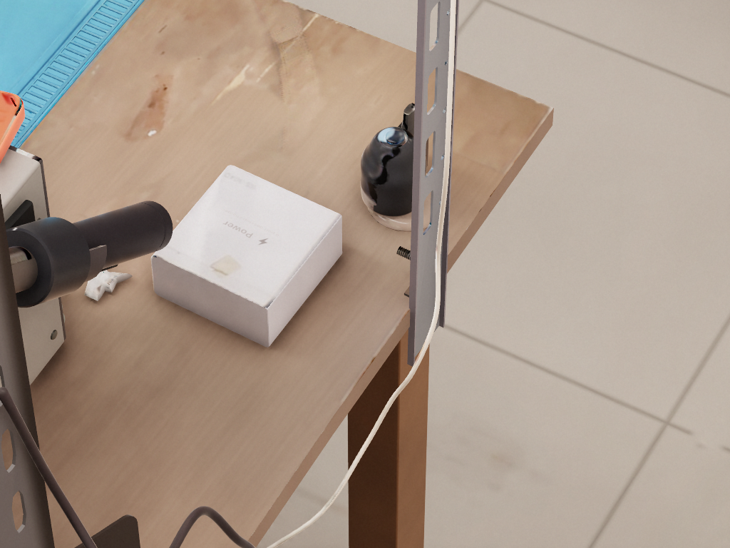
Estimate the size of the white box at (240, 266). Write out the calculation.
Physical size ≈ 9.3 cm
Opposite edges: (214, 322), (279, 186)
Apparent size = √((279 - 214)² + (322 - 186)²) = 151 px
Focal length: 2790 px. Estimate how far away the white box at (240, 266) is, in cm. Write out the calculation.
Depth = focal length · physical size / apparent size = 2790 · 9.3 / 151 = 171.8 cm
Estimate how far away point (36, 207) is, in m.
1.560
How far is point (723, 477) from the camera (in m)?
2.513
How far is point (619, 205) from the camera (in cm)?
271.9
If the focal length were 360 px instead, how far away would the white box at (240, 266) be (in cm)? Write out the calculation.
Depth = focal length · physical size / apparent size = 360 · 9.3 / 151 = 22.2 cm
